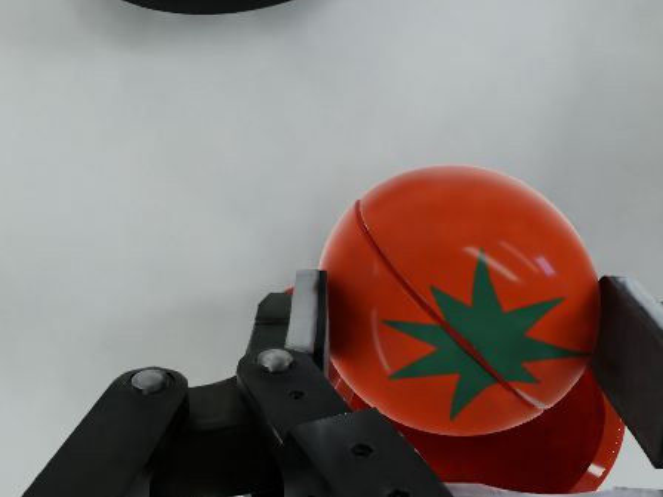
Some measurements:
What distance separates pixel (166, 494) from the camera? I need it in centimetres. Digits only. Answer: 11.2
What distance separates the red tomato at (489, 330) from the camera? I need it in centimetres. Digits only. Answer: 14.9
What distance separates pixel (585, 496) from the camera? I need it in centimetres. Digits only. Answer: 9.5
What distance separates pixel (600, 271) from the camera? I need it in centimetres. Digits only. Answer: 30.7
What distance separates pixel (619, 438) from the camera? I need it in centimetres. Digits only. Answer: 23.9
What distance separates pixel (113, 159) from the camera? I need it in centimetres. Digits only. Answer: 28.9
